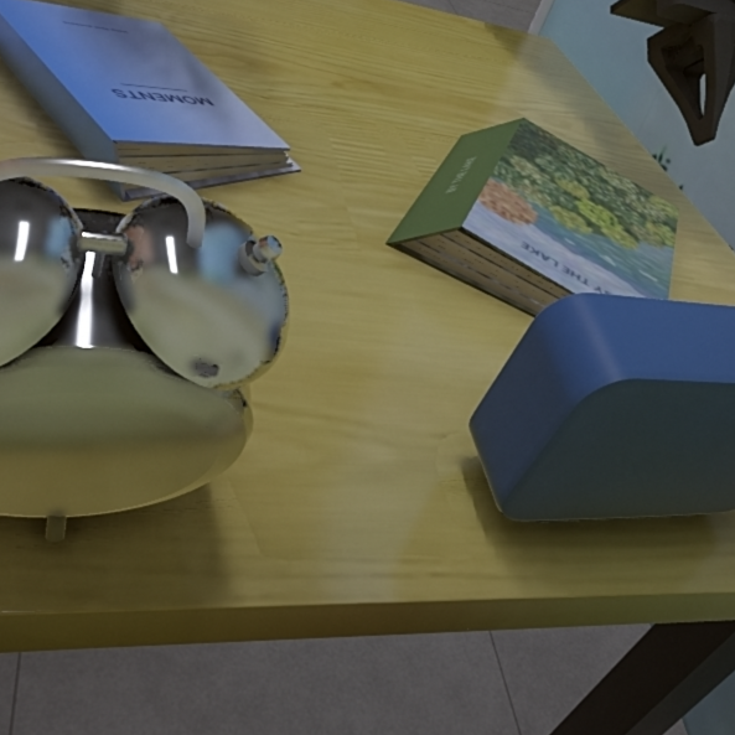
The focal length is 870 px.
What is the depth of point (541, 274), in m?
0.48
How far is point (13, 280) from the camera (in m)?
0.21
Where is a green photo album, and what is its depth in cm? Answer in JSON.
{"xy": [527, 226], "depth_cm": 51.2}
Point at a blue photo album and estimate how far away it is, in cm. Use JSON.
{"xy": [58, 58], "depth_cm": 46.6}
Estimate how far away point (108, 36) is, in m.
0.52
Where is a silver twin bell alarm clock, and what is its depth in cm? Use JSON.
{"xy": [93, 381], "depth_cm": 22.7}
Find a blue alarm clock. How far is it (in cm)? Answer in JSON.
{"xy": [635, 389], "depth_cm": 31.1}
